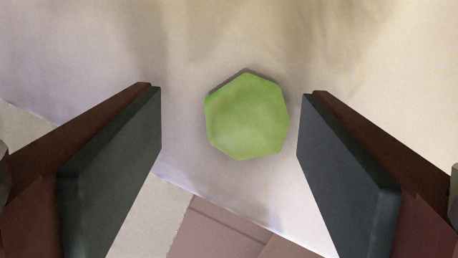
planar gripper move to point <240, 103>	0.003 m right / 0.001 m up.
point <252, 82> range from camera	0.123 m.
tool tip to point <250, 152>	0.025 m.
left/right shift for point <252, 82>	0.007 m right.
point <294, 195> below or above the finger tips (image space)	Below.
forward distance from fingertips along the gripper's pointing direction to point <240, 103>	0.016 m.
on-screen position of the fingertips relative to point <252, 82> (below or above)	Below.
